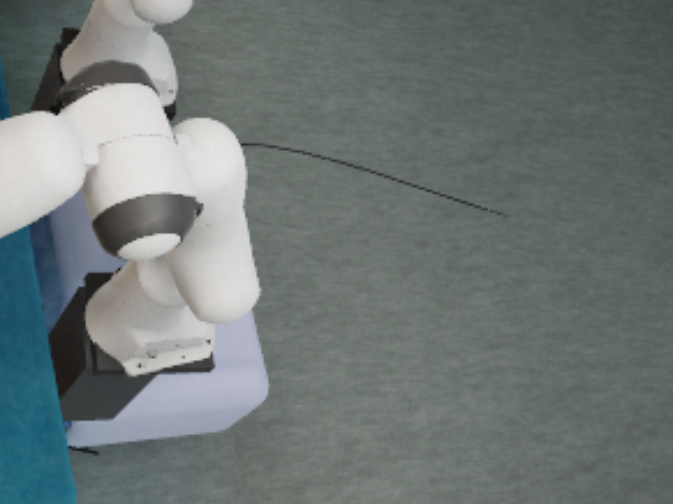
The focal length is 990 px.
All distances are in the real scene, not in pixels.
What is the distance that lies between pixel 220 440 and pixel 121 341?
3.199 ft

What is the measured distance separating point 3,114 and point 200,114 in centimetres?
118.8

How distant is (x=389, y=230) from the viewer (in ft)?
9.790

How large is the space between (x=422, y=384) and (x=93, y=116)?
1947 mm

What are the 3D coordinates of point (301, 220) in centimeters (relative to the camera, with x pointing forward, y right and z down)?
(284.7, -10.2, -9.0)

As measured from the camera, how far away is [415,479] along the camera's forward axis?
8.721ft

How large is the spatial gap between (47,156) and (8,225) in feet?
0.294

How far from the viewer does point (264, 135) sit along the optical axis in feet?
9.574

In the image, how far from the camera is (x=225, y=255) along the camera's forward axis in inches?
48.98

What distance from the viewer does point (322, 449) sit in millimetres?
2565

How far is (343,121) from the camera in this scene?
10.125ft

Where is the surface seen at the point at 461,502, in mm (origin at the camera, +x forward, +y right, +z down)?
(2696, 321, 660)

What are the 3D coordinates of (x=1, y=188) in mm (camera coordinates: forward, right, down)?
(917, -322, -61)

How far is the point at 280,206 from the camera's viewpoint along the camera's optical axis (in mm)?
2833

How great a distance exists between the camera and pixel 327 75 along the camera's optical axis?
3139mm

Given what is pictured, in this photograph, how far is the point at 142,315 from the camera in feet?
4.773
